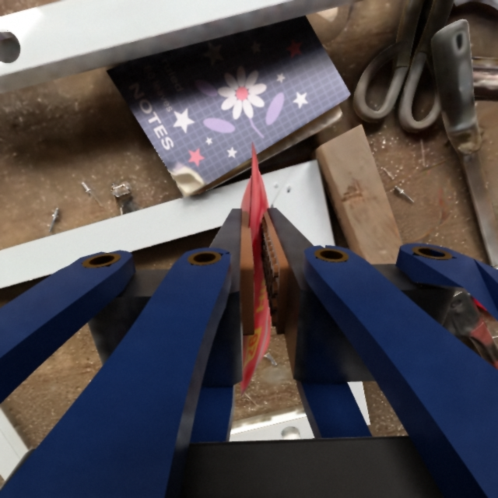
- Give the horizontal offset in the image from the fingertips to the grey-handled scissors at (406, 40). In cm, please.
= right 17.3
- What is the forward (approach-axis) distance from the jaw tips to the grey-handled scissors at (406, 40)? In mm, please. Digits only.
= 219
